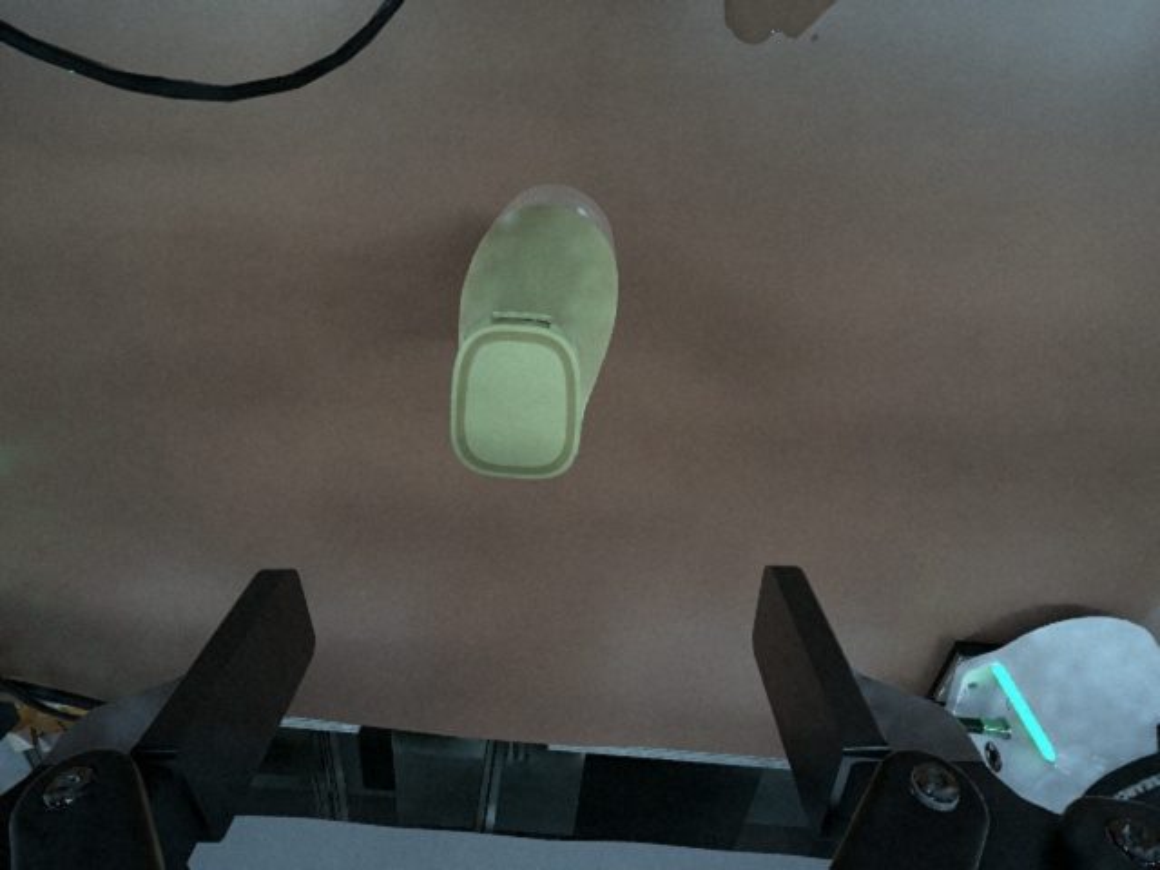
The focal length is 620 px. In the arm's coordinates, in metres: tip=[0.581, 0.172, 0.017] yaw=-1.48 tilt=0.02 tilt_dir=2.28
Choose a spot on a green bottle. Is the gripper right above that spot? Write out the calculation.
Green bottle: pixel (562, 336)
Going straight down, the gripper lands at: (553, 420)
Offset right in the image ≈ 0.002 m
Offset up in the image ≈ 0.025 m
Image right, in the arm's axes = (cos(yaw), sin(yaw)) = (cos(-1.48), sin(-1.48)) = (0.091, -0.996)
Image up, in the arm's axes = (-sin(yaw), cos(yaw)) = (0.996, 0.091)
Move = offset right × image right + offset up × image up = 0.002 × (0.091, -0.996) + 0.025 × (0.996, 0.091) = (0.025, 0.000) m
New position = tip + move = (0.581, 0.172) + (0.025, 0.000) = (0.606, 0.172) m
Length of the move = √(0.025² + 0.000²) = 0.025 m
Lined up (within 0.02 m)? 0.025 ≥ 0.02, so no
